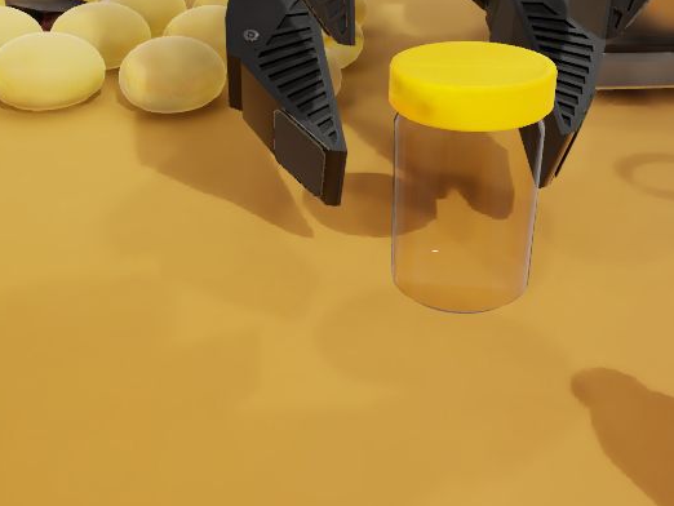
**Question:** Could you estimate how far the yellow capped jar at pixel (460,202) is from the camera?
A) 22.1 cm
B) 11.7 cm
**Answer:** A)

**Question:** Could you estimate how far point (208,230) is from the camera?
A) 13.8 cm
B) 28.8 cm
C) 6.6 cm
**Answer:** B)

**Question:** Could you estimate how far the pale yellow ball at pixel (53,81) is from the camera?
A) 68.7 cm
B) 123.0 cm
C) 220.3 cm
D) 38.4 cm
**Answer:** D)

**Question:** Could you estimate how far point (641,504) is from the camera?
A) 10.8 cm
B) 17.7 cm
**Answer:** B)

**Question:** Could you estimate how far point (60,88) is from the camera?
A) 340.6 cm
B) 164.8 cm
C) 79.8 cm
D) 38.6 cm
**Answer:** D)

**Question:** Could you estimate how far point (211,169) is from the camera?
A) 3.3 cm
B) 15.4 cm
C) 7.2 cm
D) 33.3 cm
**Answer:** D)

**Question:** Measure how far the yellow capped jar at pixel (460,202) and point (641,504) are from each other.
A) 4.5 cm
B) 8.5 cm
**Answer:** B)

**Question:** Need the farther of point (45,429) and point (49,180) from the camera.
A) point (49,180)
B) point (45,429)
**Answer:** A)

